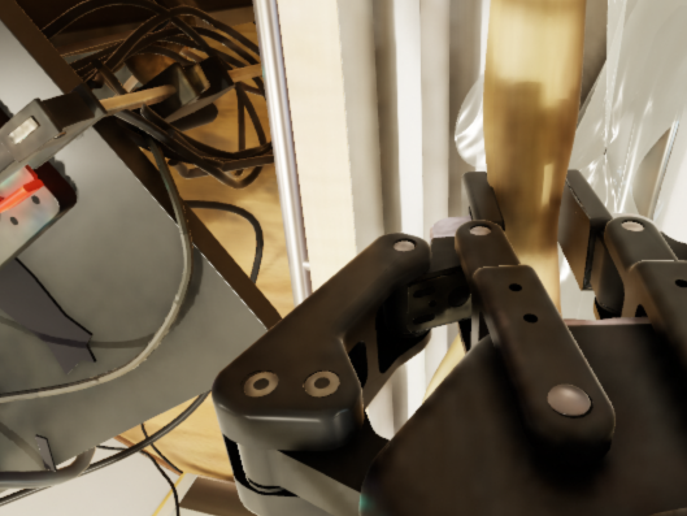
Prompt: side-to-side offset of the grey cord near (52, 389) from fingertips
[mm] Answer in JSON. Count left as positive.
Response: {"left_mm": 249}

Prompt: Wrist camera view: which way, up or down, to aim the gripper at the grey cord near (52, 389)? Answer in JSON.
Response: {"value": "down"}

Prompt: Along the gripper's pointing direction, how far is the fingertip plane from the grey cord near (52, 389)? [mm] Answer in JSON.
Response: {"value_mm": 80}

